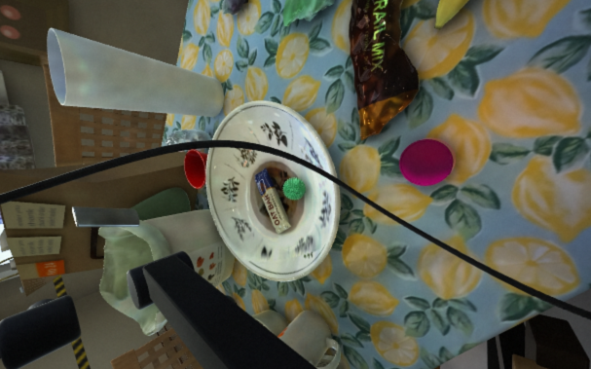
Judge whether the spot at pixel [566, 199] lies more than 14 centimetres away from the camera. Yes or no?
yes
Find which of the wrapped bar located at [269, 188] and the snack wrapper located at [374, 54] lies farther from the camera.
the wrapped bar
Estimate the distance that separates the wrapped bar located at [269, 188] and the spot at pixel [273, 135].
about 10.5 centimetres
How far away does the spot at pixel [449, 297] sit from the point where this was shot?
about 31.1 centimetres
